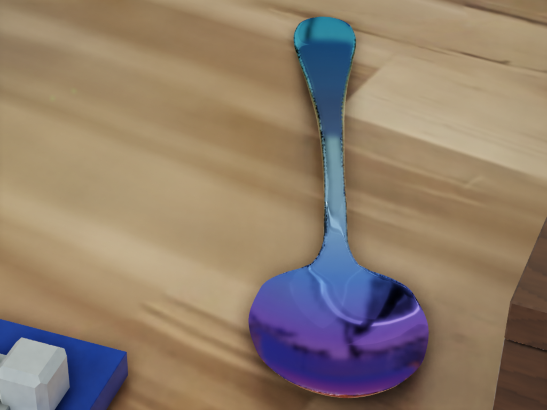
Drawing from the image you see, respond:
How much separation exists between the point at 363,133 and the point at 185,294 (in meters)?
0.095

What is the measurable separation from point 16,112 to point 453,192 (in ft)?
0.461

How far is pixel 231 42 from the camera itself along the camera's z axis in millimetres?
465

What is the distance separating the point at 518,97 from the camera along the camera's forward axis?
439 millimetres

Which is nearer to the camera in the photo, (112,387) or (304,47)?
(112,387)

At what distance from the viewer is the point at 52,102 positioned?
1.414ft

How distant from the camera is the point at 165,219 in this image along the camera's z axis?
382mm

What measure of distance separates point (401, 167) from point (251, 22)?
100 millimetres

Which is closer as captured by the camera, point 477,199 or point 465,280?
point 465,280

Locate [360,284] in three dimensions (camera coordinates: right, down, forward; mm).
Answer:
(23, 21, 352)

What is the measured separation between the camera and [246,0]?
0.490 m

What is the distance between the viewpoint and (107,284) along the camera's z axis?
0.358 m

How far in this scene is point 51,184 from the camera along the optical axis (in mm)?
395

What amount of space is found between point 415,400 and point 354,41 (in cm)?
17.3

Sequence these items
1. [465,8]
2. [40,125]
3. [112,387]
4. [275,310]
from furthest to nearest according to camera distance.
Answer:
[465,8], [40,125], [275,310], [112,387]

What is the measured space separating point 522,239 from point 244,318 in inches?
3.37

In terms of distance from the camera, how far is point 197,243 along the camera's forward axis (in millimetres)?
374

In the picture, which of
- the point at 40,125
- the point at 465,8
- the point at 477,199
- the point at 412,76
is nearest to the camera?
the point at 477,199

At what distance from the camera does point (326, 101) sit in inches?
16.52

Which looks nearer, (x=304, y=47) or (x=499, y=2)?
(x=304, y=47)

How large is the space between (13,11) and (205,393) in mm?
206

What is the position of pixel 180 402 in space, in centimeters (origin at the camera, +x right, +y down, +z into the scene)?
(-2.2, 4.8, 32.3)

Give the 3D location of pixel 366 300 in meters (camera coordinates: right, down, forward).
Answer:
(0.024, 0.025, 0.349)
